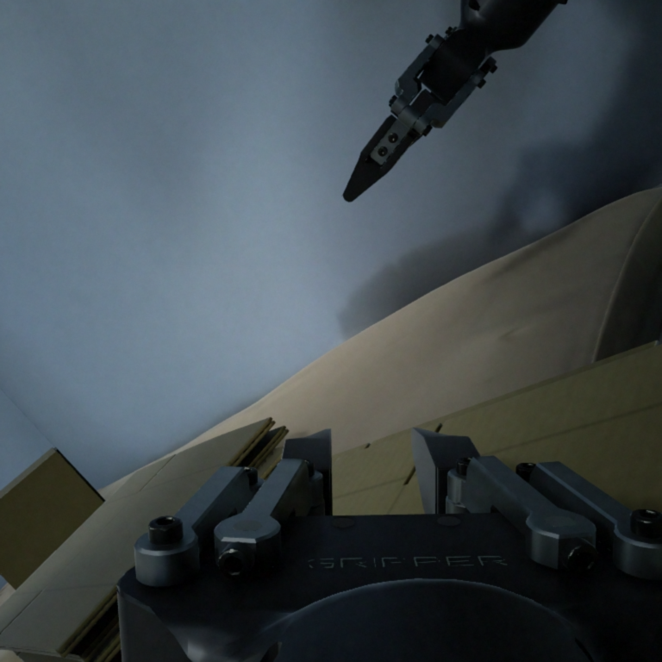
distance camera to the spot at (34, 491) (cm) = 83
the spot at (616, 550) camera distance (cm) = 12
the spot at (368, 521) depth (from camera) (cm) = 14
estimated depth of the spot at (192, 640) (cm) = 10
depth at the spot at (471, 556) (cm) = 12
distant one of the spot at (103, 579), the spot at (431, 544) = spot at (103, 579)
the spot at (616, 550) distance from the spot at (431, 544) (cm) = 3
